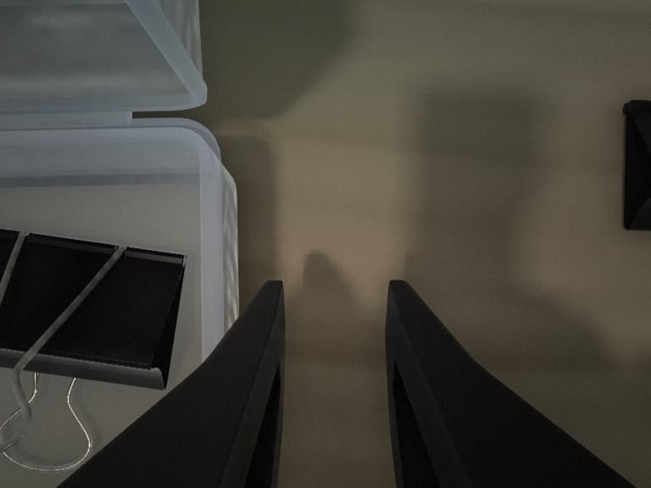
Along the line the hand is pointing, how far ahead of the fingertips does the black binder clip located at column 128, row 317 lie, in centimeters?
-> 0.8 centimeters
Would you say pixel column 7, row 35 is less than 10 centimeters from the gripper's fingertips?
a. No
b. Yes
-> b. Yes
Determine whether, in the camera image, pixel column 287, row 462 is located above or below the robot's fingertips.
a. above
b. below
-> b. below
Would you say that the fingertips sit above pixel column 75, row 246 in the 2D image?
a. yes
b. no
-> b. no
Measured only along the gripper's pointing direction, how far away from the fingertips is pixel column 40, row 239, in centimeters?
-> 2.5 centimeters
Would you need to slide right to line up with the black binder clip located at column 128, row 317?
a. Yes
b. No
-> b. No
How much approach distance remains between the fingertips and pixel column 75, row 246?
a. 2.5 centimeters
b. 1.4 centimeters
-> a. 2.5 centimeters
